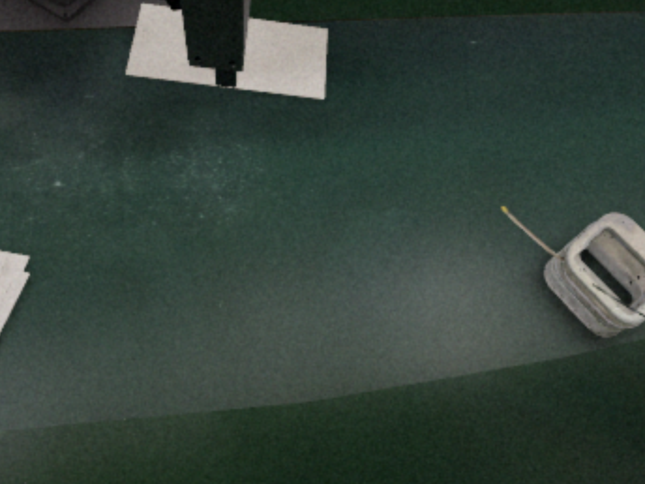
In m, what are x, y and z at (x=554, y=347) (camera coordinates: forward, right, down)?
(0.515, 0.223, 0.102)

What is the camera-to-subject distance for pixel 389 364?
486 millimetres

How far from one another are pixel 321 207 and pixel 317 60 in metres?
0.183

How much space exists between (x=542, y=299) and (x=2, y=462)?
0.495 m

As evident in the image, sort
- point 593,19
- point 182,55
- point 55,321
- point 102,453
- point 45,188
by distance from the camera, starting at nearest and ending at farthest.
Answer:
point 102,453
point 55,321
point 45,188
point 182,55
point 593,19

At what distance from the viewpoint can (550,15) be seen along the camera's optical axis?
2.273 feet

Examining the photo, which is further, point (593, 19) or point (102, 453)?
point (593, 19)

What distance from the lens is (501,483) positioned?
0.460 m

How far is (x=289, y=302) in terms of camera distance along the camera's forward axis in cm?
49.5

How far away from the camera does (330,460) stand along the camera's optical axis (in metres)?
0.447

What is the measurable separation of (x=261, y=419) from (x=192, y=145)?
27.6 cm

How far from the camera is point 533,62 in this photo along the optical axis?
25.84 inches

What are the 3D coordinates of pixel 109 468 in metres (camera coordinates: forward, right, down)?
(0.422, -0.168, 0.178)

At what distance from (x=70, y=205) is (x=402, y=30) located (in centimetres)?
42.4

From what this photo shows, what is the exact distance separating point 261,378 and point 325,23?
0.415 metres

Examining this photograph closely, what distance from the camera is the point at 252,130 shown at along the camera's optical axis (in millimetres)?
561

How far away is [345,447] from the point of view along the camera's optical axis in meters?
0.453

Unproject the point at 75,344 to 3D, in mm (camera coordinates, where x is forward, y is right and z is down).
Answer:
(454, -209, 87)

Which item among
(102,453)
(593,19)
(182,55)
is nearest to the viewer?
(102,453)

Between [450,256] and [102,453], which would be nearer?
[102,453]

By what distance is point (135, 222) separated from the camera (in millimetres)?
503

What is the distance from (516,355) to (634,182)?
0.264m

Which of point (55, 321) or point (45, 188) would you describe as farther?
point (45, 188)
